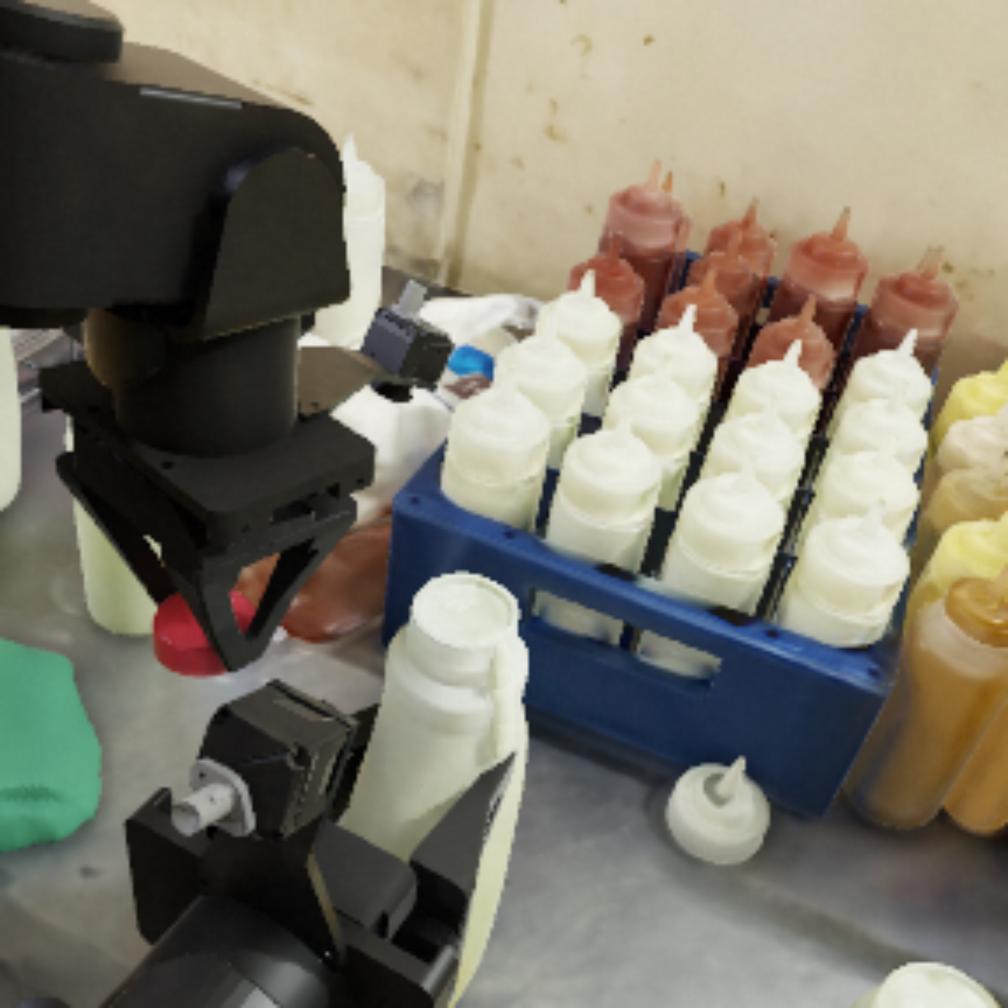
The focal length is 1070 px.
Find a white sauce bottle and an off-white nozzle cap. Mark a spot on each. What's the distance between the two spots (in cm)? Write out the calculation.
White sauce bottle: pixel (610, 526), depth ~ 57.9 cm
Off-white nozzle cap: pixel (705, 792), depth ~ 58.1 cm
Difference in the image plane ~ 15.3 cm
Depth difference = 58.1 - 57.9 = 0.2 cm
Total distance = sqrt(difference in the image plane**2 + depth difference**2) = sqrt(15.3**2 + 0.2**2) = 15.3 cm
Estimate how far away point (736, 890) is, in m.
0.568
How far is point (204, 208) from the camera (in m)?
0.287
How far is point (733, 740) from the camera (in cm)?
60.4
